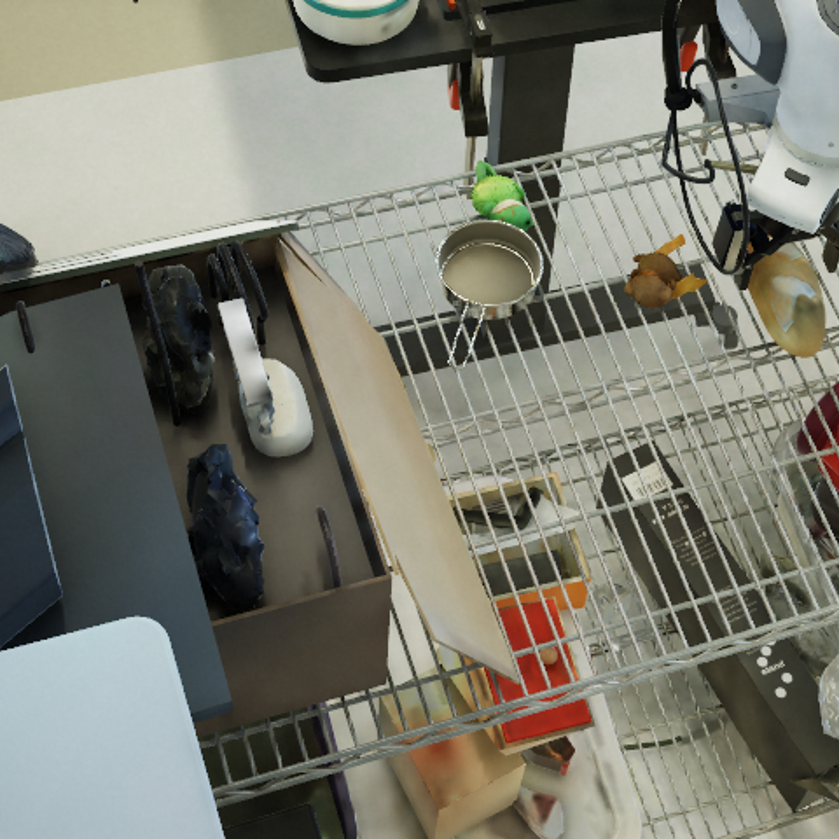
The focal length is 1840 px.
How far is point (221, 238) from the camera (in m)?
1.39
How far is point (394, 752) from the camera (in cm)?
146.8
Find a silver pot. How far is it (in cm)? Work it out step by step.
Location: (500, 284)
Edge pixels: (445, 297), (536, 285)
Span in pixels = sqrt((536 - 445)^2 + (297 - 285)^2) = 92 px
True span ≈ 8.2 cm
Depth = focal length * true span / span in pixels = 1840 * 8.2 / 92 = 164.0 cm
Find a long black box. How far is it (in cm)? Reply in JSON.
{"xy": [785, 719], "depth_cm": 201.0}
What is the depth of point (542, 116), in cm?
204.7
